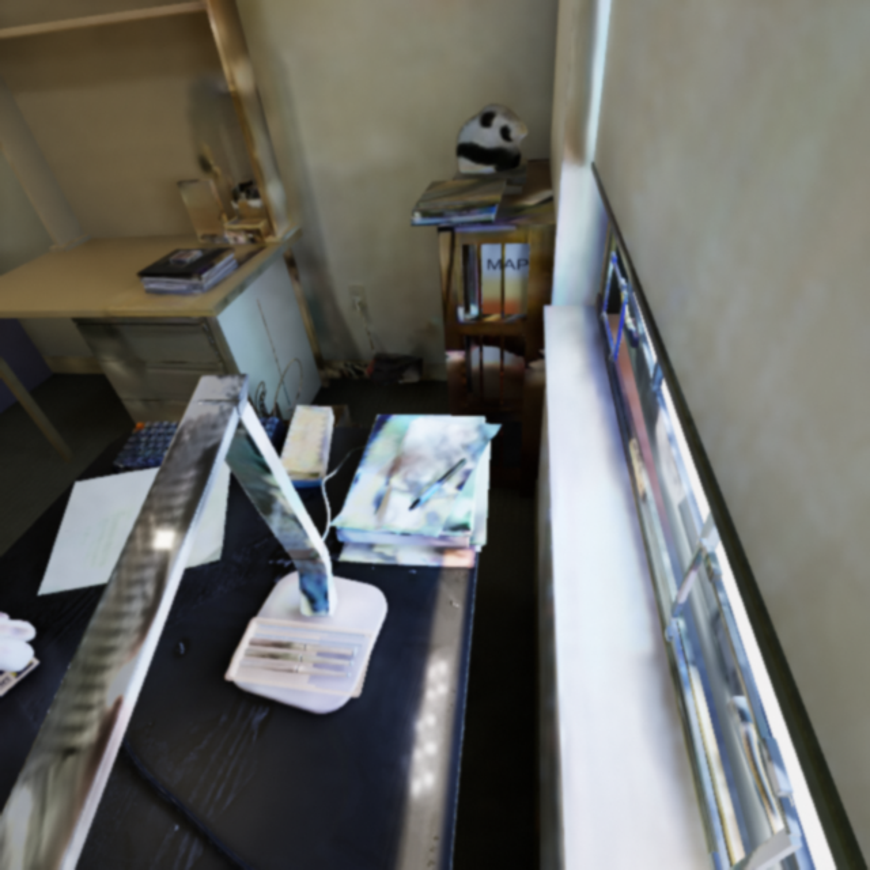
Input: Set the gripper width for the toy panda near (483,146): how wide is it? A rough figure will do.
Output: approximately 0.18 m
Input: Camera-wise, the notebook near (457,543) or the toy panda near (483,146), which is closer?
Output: the notebook
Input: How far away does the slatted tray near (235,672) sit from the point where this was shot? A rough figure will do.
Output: approximately 0.64 m
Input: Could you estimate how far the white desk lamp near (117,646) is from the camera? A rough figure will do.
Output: approximately 0.30 m
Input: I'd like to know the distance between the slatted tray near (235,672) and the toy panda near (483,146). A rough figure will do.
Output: approximately 1.41 m
